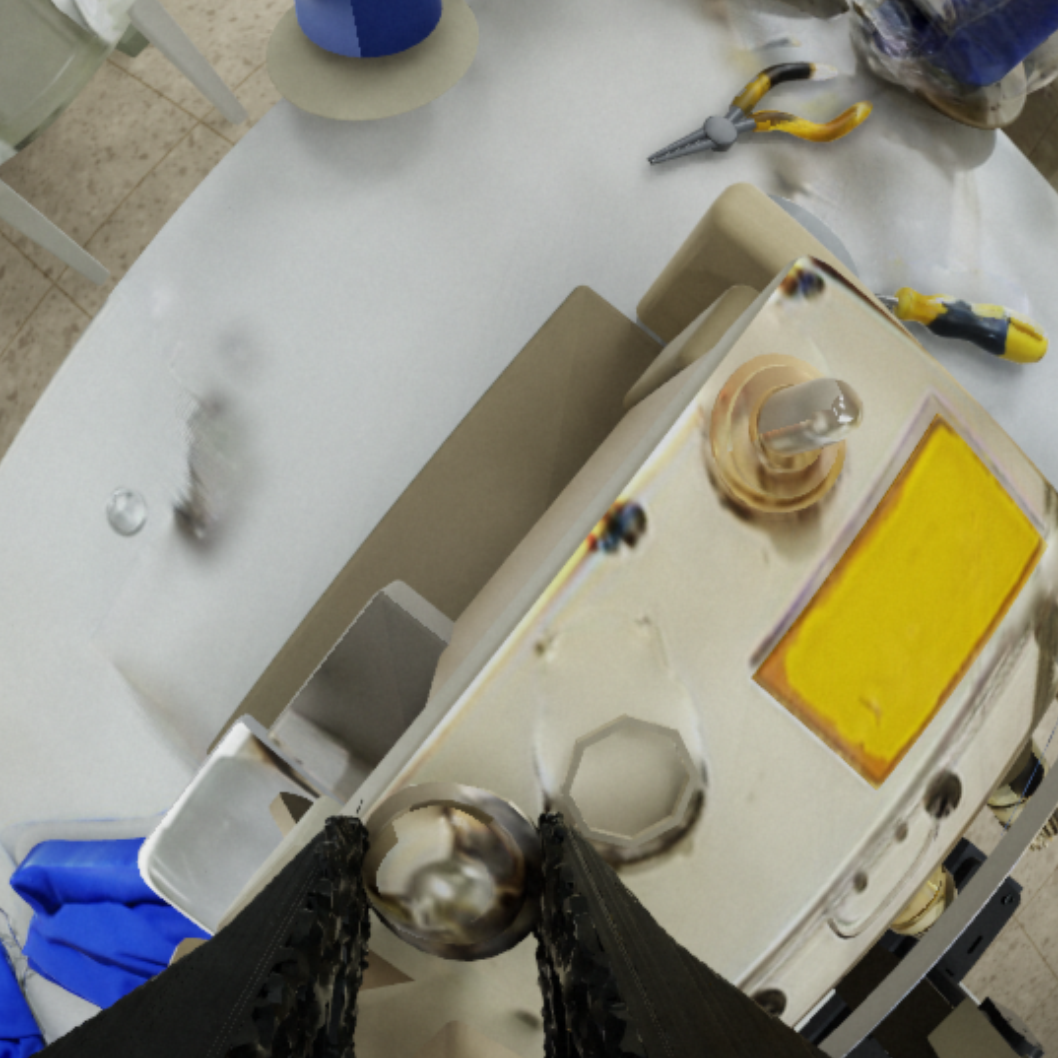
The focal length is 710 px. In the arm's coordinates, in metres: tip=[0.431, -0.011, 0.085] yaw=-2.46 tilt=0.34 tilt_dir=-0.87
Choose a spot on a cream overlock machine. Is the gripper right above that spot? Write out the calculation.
Cream overlock machine: pixel (753, 584)
Spot straight below the gripper: (454, 808)
Offset right in the image ≈ 0.048 m
Offset up in the image ≈ 0.037 m
Image right, in the arm's axes = (cos(yaw), sin(yaw)) = (cos(-2.46), sin(-2.46)) = (-0.777, -0.630)
Image up, in the arm's axes = (-sin(yaw), cos(yaw)) = (0.630, -0.777)
Move = offset right × image right + offset up × image up = 0.048 × (-0.777, -0.630) + 0.037 × (0.630, -0.777) = (-0.014, -0.059) m
Target = tip + move = (0.431, -0.011) + (-0.014, -0.059) = (0.417, -0.070) m
Distance to move = √((-0.014)² + (-0.059)²) = 0.061 m
Lined up (within 0.02 m)? 0.061 ≥ 0.02, so no
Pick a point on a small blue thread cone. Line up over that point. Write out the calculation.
Small blue thread cone: pixel (365, 6)
Spot straight below the gripper: (454, 808)
Offset right in the image ≈ -0.043 m
Offset up in the image ≈ 0.273 m
Image right, in the arm's axes = (cos(yaw), sin(yaw)) = (cos(-2.46), sin(-2.46)) = (-0.777, -0.630)
Image up, in the arm's axes = (-sin(yaw), cos(yaw)) = (0.630, -0.777)
Move = offset right × image right + offset up × image up = -0.043 × (-0.777, -0.630) + 0.273 × (0.630, -0.777) = (0.205, -0.185) m
Target = tip + move = (0.431, -0.011) + (0.205, -0.185) = (0.636, -0.196) m
Distance to move = √(0.205² + (-0.185)²) = 0.276 m
Lined up to begin with (within 0.02 m)? 0.276 ≥ 0.02, so no
